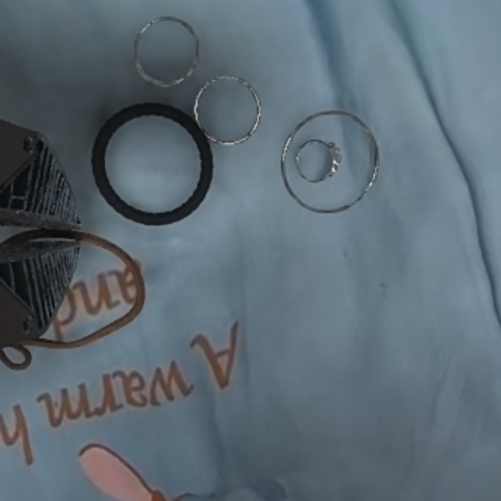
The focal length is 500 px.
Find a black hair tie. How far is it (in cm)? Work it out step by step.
Pixel: (100, 161)
Endpoints: (90, 163), (213, 163)
Span in the image = 213 - 90 = 123 px
Physical span ≈ 5.5 cm
Depth = focal length × physical span / span in the image = 500 × 5.5 / 123 = 22.4 cm
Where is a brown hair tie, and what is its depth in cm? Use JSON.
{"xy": [27, 237], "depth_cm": 19.4}
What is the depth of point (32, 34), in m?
0.23
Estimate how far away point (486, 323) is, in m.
0.22
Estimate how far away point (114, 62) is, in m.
0.23
